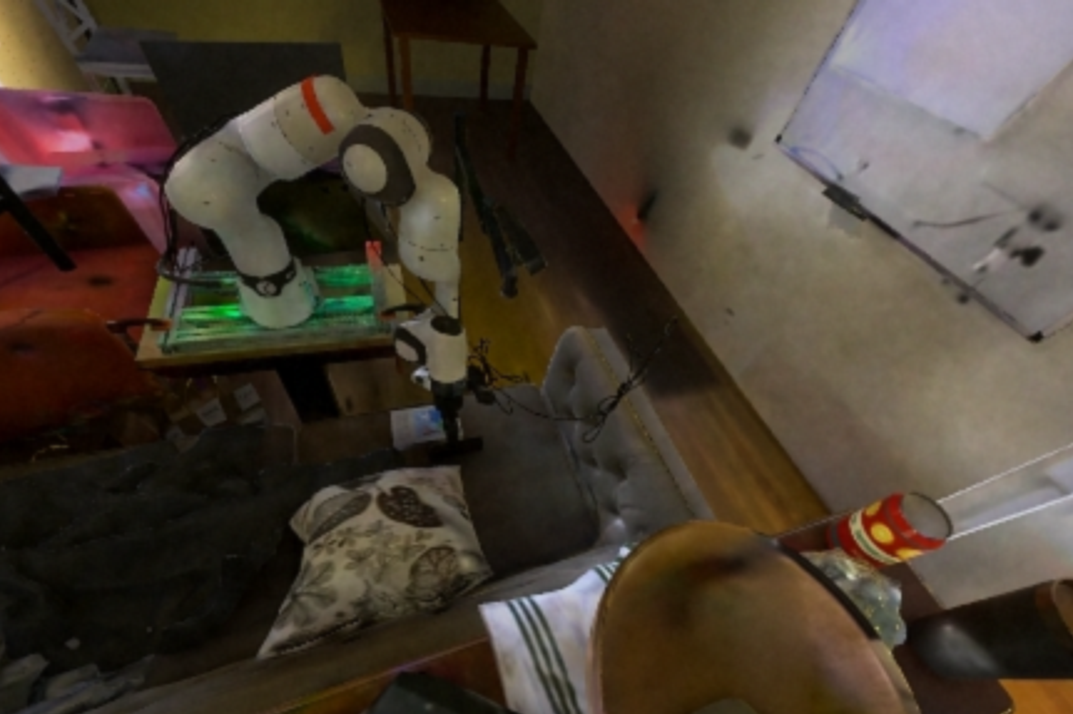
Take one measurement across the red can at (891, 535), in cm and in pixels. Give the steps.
Actual size ≈ 7.3 cm
Opposite edges: (879, 500), (900, 562)
Size in pixels = √((900 − 879)² + (562 − 500)²) = 65 px
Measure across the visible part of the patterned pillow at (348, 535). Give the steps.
Actual size ≈ 30.0 cm
Opposite edges: (333, 485), (375, 624)
Size in pixels = √((375 − 333)² + (624 − 485)²) = 145 px
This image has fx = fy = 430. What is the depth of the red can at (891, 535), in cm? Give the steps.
Depth = focal length × actual size / size in pixels = 430 × 7.3 / 65 = 48.3 cm
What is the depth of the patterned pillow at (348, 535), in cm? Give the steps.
Depth = focal length × actual size / size in pixels = 430 × 30.0 / 145 = 89.0 cm
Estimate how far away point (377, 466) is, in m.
1.123
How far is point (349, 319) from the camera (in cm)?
107.8
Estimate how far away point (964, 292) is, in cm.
134.5
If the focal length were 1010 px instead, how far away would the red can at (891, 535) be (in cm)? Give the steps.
Depth = focal length × actual size / size in pixels = 1010 × 7.3 / 65 = 113.4 cm
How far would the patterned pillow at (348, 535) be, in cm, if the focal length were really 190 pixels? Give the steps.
Depth = focal length × actual size / size in pixels = 190 × 30.0 / 145 = 39.3 cm
